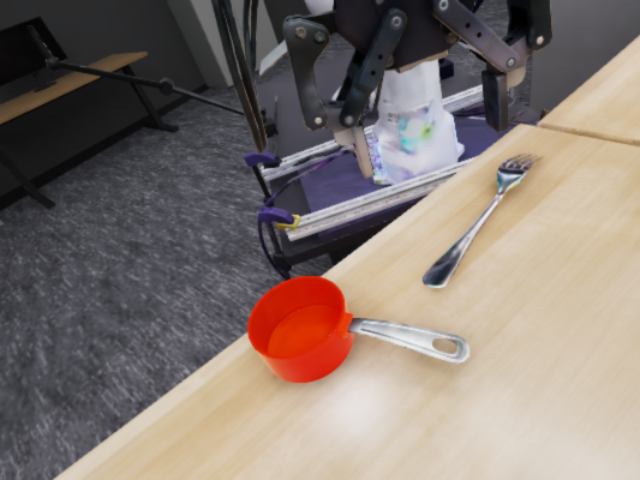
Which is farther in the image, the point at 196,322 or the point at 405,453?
the point at 196,322

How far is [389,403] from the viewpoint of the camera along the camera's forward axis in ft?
0.805

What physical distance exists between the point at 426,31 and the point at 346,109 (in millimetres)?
60

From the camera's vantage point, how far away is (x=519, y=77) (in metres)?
0.234

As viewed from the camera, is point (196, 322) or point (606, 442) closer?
point (606, 442)

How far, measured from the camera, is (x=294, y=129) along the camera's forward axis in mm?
1101

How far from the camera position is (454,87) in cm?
101.9

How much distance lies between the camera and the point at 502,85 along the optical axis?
23.3 cm

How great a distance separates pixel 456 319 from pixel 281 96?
1.208 metres

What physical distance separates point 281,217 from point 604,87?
486 mm

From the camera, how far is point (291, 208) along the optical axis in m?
0.811

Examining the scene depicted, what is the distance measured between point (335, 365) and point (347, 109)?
17.0 cm

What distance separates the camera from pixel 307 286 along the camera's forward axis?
30.8 centimetres

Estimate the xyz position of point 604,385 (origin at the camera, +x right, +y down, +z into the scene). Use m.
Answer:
(0.164, 0.084, 0.215)

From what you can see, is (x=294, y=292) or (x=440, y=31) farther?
(x=294, y=292)

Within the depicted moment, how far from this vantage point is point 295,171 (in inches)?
36.27

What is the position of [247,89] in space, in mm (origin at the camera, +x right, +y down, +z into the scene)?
(-45, -95, 246)
